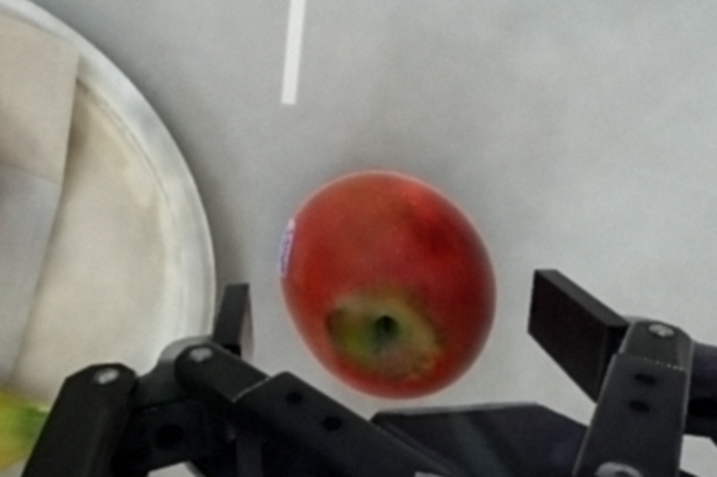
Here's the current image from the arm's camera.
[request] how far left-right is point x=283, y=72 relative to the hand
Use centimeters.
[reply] Left by 3.1 cm.
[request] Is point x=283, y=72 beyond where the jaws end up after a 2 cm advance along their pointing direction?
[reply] Yes.
